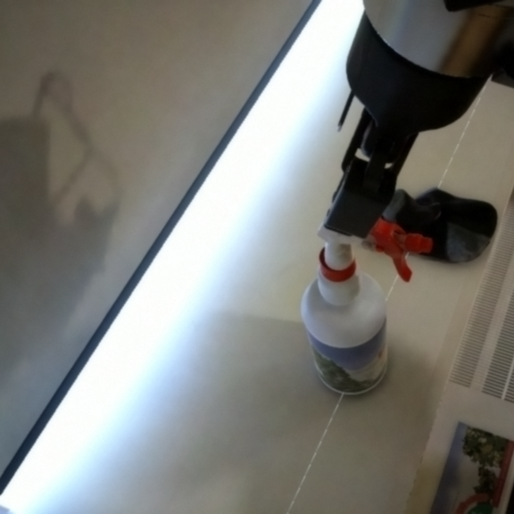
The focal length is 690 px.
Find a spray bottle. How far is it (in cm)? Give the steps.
Pixel: (330, 315)
Edge pixels: (306, 328), (386, 326)
Size in pixels = √((386 − 306)² + (328 − 326)²) = 80 px
True size ≈ 8.3 cm
Distance from the camera = focal length × true size ÷ size in pixels = 690 × 8.3 ÷ 80 = 71.6 cm
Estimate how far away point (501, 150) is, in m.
0.95
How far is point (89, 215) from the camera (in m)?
0.77
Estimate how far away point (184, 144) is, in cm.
89.4
